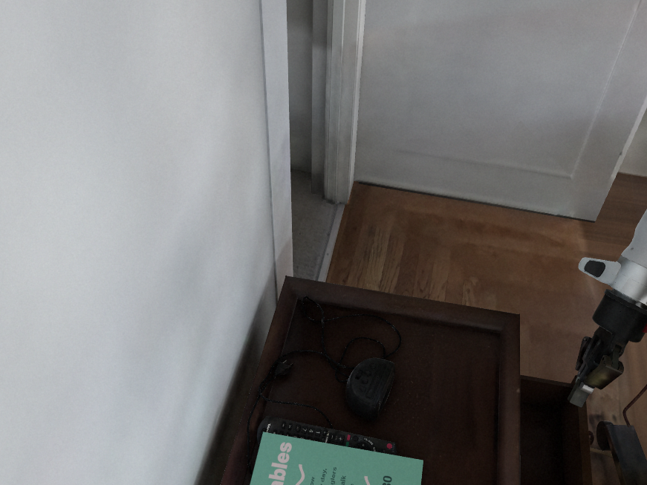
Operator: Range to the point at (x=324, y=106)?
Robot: 2094 millimeters.
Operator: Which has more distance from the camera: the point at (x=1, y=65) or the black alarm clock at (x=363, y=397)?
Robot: The black alarm clock at (x=363, y=397).
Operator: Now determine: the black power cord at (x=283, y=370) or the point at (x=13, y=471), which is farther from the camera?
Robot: The black power cord at (x=283, y=370).
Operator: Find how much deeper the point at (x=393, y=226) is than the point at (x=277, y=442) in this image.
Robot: 1310 millimeters.
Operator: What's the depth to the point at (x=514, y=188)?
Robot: 2276 millimeters.
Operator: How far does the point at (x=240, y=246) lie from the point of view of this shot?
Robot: 996 millimeters.
